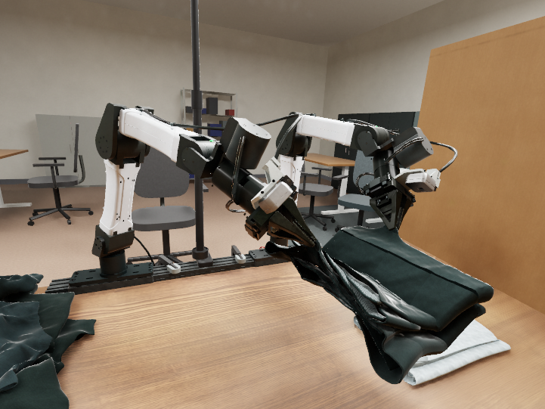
Could you check which is nearer to the camera, the surface at [482, 380] or the folded black clothes at pixel [428, 312]?
a) the folded black clothes at pixel [428, 312] b) the surface at [482, 380]
-> a
Which is at a greater distance from the camera, the surface at [538, 286] or the crumpled dark clothes at pixel [45, 406]?
a) the crumpled dark clothes at pixel [45, 406] b) the surface at [538, 286]
-> b
What is the true 3D distance from the surface at [163, 345] to the crumpled dark clothes at pixel [45, 406]?
a) 34.9 inches b) 3.6 inches c) 7.6 inches d) 16.3 inches
-> c
I want to know how far the surface at [163, 345] is from the camera.
a) 96.7 inches b) 47.0 inches c) 22.8 inches d) 198.9 inches
-> c
How far off is the surface at [279, 221] from whoever took this picture?
a) 17.1 inches b) 7.8 inches
-> a
How far away does the surface at [441, 282] sit from the point where this was shot?
a) 17.3 inches b) 8.9 inches
-> a
